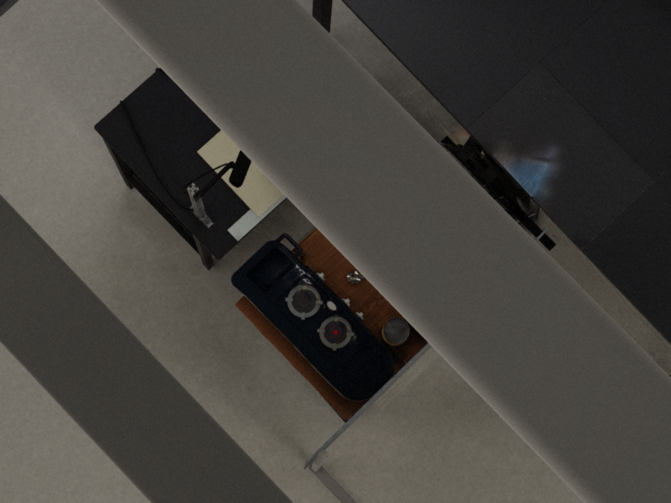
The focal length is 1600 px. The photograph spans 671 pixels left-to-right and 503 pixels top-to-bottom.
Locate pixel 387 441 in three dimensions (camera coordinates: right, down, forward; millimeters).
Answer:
(151, 551, 4658)

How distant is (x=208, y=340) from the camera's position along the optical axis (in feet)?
15.391

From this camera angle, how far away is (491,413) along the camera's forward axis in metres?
4.680

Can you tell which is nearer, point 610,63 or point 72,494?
point 610,63

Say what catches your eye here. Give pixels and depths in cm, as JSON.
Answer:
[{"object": "dark blue toy stove", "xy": [274, 285], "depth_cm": 398.9}]

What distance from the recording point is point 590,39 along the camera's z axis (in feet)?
13.487

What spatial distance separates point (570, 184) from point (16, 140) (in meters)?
1.710

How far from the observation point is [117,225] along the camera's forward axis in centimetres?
473.8

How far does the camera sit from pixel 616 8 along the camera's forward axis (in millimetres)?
4126

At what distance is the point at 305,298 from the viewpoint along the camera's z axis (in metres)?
3.985

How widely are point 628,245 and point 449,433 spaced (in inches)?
36.68

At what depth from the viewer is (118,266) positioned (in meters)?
4.719

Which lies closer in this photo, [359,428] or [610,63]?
[610,63]

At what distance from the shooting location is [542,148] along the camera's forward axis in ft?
13.324

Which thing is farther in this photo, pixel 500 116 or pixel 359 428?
pixel 359 428

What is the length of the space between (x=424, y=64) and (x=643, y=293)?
2.617 feet

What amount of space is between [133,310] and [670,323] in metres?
1.591

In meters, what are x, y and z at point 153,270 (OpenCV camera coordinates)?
(-0.535, 0.057, 4.720)
